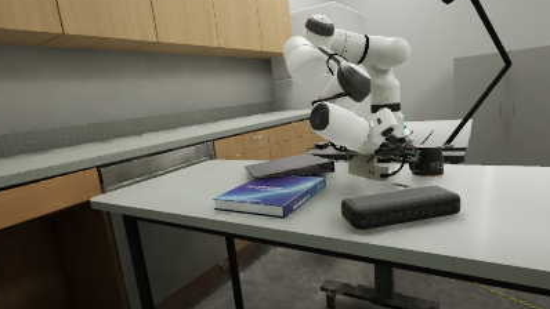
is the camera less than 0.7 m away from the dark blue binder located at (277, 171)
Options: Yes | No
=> No
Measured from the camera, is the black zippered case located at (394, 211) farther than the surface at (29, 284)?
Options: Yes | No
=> No
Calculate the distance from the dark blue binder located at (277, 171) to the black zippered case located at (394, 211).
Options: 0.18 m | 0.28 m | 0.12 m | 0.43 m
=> 0.43 m
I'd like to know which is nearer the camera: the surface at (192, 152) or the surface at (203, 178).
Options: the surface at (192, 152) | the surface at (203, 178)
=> the surface at (203, 178)
